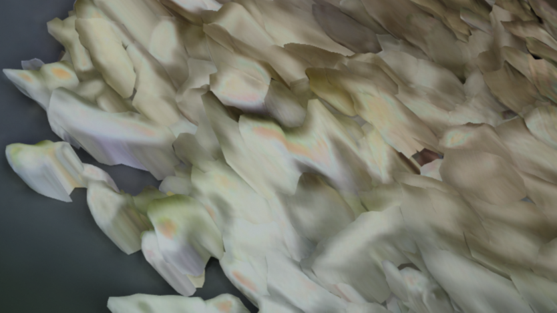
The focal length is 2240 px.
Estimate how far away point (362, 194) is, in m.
0.929
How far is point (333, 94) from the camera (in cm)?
95.9
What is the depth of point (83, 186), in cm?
94.0
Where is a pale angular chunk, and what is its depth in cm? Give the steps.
Position in the image: (53, 169)
Edge pixels: (18, 175), (84, 168)
Size in pixels = sqrt((84 - 18)^2 + (175 - 168)^2) = 66 px
Physical size: about 2.8 cm
Depth = focal length * physical size / size in pixels = 2240 * 2.8 / 66 = 95.0 cm
